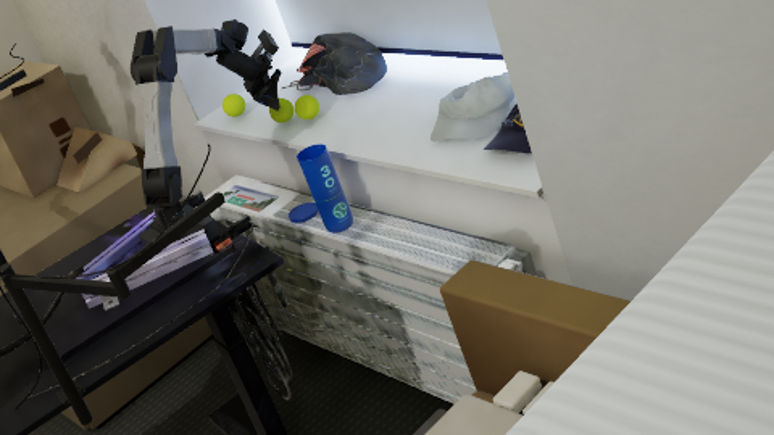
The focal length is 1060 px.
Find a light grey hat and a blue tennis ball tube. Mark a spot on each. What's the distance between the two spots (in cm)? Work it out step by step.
Light grey hat: pixel (465, 116), depth ≈ 240.3 cm
Blue tennis ball tube: pixel (313, 158), depth ≈ 253.4 cm
Difference in the image plane ≈ 35.5 cm
Depth difference = 253.4 − 240.3 = 13.1 cm
Total distance = √(difference in the image plane² + depth difference²) = √(35.5² + 13.1²) = 37.8 cm
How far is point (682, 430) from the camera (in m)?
0.905
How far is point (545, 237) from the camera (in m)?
2.149
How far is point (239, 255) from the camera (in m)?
2.340
